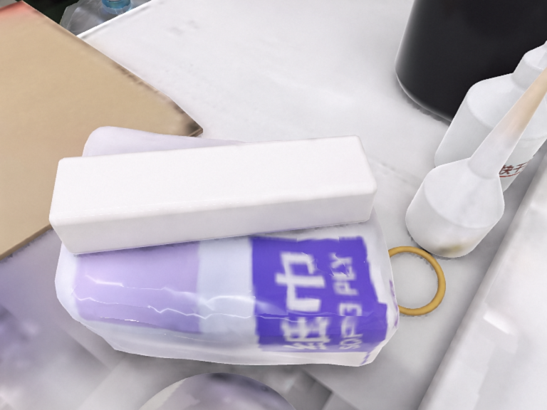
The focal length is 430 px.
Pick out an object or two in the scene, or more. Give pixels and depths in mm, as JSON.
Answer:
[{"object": "glue bottle", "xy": [471, 207], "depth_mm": 199}, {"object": "elastic band", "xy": [426, 310], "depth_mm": 204}, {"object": "white rectangular block", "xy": [301, 198], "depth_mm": 136}]

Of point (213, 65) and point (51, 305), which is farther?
point (213, 65)

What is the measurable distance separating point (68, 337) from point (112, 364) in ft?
0.079

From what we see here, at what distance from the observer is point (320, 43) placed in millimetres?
335

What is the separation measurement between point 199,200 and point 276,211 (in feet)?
0.082

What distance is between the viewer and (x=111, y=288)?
13.4 centimetres

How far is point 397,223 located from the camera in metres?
0.238

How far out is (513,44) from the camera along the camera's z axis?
232mm

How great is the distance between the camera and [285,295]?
0.135 m

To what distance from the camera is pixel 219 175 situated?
0.449ft

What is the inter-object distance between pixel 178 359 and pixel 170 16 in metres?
0.267

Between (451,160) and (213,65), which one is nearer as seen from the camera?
(451,160)

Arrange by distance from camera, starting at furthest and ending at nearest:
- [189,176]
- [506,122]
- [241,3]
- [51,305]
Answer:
[241,3] > [51,305] > [506,122] > [189,176]

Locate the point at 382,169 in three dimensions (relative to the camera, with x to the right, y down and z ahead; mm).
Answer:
(66, -22, 261)

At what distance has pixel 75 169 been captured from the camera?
13.4 centimetres

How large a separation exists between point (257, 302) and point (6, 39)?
0.284m

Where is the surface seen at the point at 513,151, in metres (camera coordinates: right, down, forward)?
(0.122, -0.027, 0.220)

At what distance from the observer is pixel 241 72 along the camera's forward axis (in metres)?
0.305
